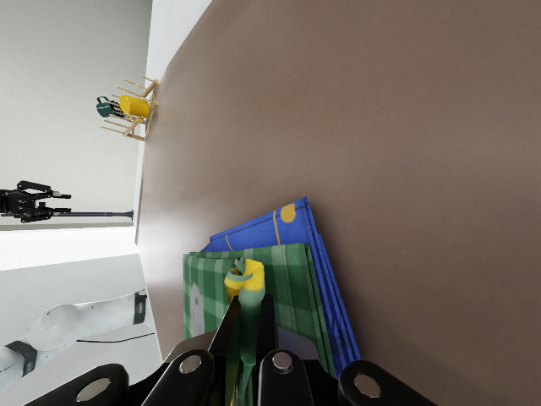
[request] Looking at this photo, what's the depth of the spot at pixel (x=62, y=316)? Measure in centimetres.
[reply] 50.1 centimetres
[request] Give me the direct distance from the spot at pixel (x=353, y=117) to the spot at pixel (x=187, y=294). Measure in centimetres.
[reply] 27.3 centimetres
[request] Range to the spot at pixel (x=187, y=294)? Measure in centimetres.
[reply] 22.0 centimetres
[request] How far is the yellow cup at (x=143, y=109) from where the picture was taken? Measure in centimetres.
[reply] 65.0 centimetres
